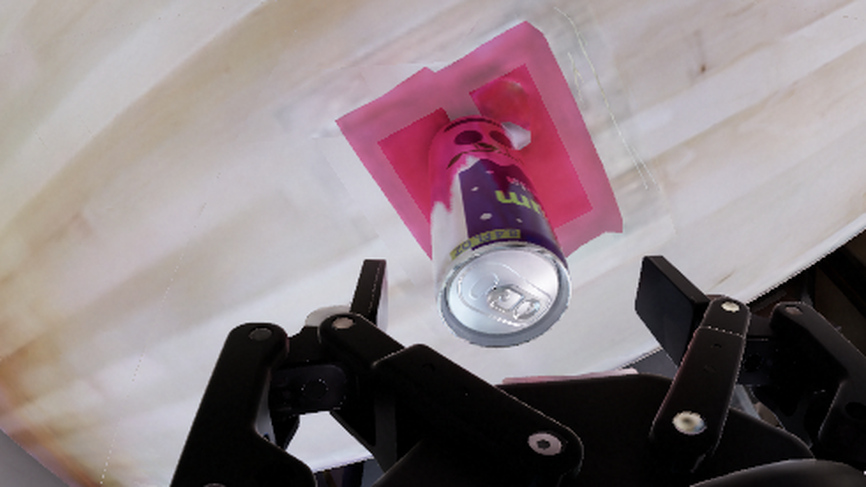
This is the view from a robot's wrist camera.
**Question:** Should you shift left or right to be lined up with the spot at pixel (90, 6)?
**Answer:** left

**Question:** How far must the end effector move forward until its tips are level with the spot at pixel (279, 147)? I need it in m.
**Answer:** approx. 0.140m

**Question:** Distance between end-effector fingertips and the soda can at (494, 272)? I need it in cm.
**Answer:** approx. 0.9cm

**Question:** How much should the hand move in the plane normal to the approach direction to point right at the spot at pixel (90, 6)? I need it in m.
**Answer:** left 0.241m, then up 0.115m

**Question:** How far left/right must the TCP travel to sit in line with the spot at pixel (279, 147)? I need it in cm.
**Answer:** left 12.0cm

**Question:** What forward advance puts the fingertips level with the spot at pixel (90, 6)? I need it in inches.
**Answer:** approx. 4.7in

